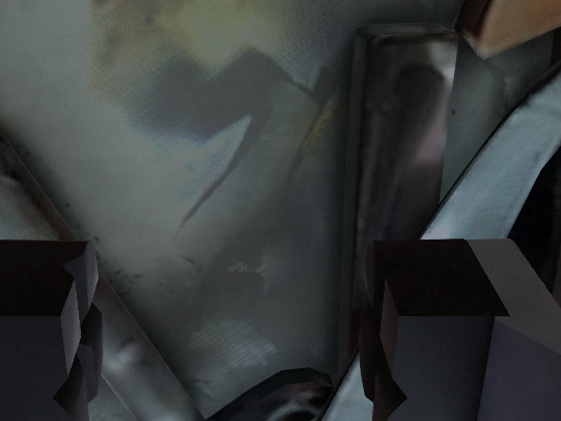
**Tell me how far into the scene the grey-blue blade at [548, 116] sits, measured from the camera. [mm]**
271

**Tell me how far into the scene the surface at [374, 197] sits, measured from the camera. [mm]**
272

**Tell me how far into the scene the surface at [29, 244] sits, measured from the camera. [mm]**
78

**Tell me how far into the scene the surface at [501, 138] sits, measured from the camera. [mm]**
270

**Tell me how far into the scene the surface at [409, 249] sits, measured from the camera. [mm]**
80

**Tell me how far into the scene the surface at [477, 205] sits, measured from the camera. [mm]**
279

